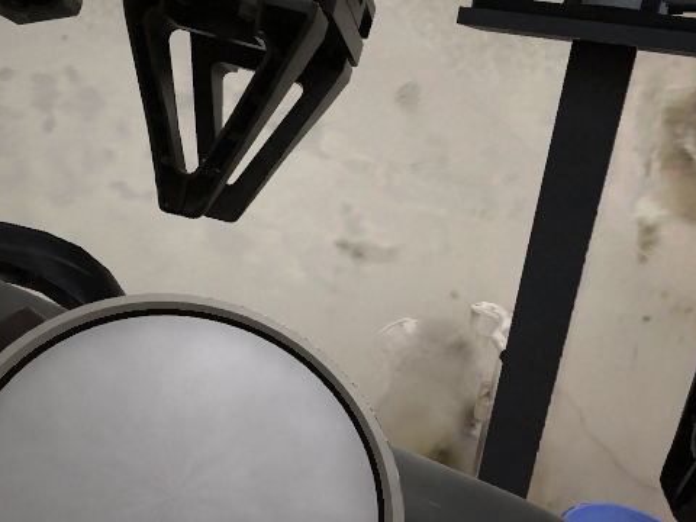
Q: how far away is the point at <51, 442> from the point at <166, 399>
(Unit: inches)
A: Straight-line distance, the point at <166, 399> to the point at <51, 442>: 1.1 inches.
Q: How far back from the lens is the point at <166, 384>, in inches?
A: The point at <166, 384> has a depth from the camera of 7.1 inches.
Q: From the camera, how far is the point at <51, 442>, in inches?
A: Relative to the camera, the point at <51, 442> sits at a depth of 6.8 inches.
Q: Which is nearest the camera out of the point at <197, 109> and the point at <516, 321>?
A: Of the point at <197, 109> and the point at <516, 321>, the one in front from the camera's view is the point at <197, 109>.
Q: I'd like the distance from the camera to the point at <237, 64>. (Unit: inches)
A: The camera is separated from the point at <237, 64> by 10.3 inches.
Q: Between the point at <237, 64> and the point at <197, 109>, how far is it, in inches?
A: In the real scene, the point at <197, 109> and the point at <237, 64> are separated by 0.9 inches, point to point.
Q: From this vantage point, how far off is the point at <166, 399>, in inches?
A: Looking through the camera, the point at <166, 399> is about 7.1 inches away.
